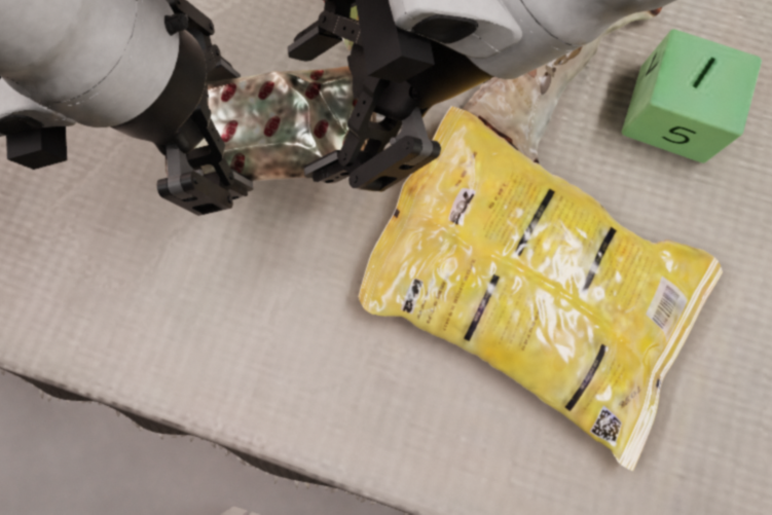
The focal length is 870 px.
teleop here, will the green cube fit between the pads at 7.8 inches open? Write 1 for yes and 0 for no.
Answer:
1
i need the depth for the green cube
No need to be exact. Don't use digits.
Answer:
Twenty-six inches
